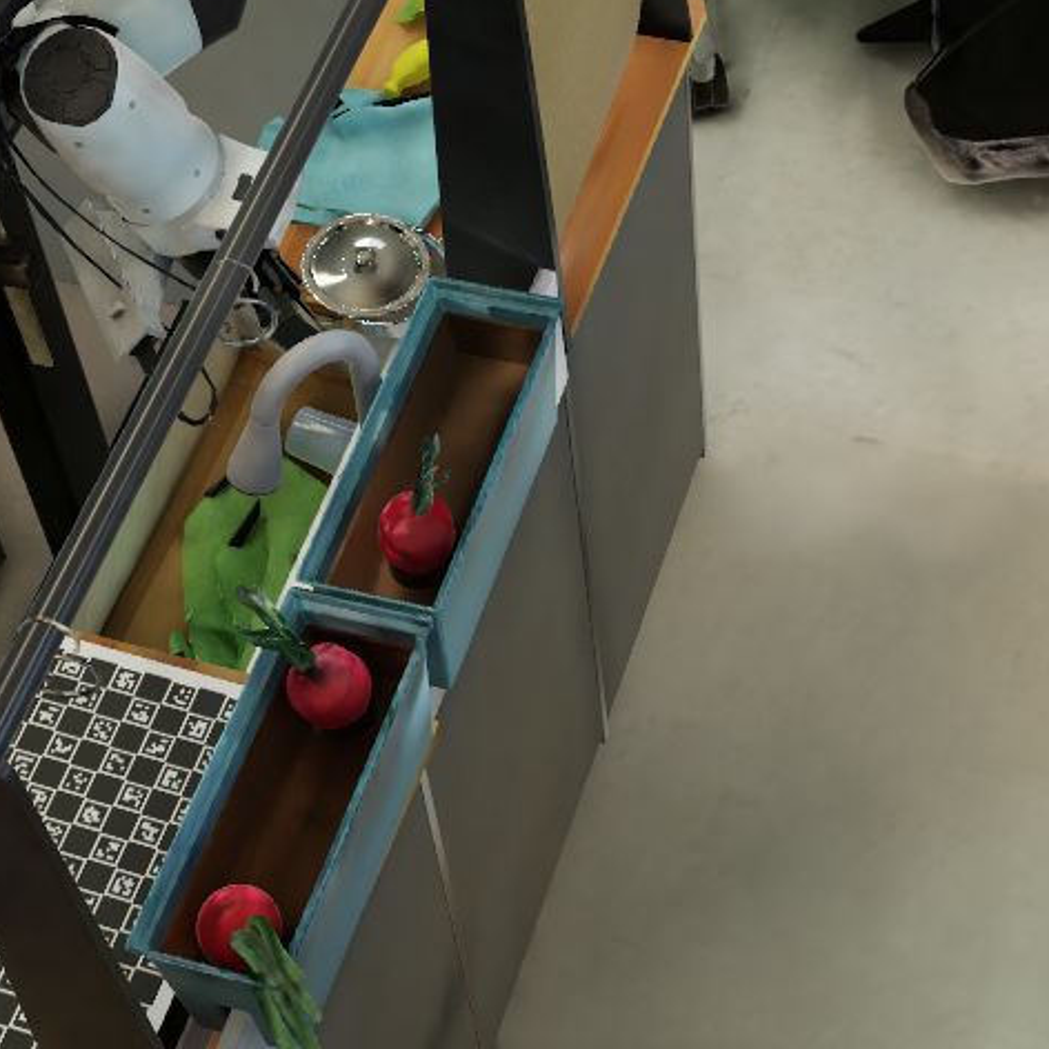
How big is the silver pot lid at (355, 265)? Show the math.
True size ≈ 10.0 cm
Edges: (300, 265), (431, 265)
Apparent size = 431 − 300 = 131 px
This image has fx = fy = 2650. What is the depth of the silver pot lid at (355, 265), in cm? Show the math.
Distance from the camera = focal length × true size / apparent size = 2650 × 10.0 / 131 = 202.3 cm
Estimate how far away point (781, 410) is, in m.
2.65
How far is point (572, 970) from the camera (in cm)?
228.4
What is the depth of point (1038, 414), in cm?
260.9
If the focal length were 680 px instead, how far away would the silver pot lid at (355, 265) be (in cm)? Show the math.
Distance from the camera = focal length × true size / apparent size = 680 × 10.0 / 131 = 51.9 cm
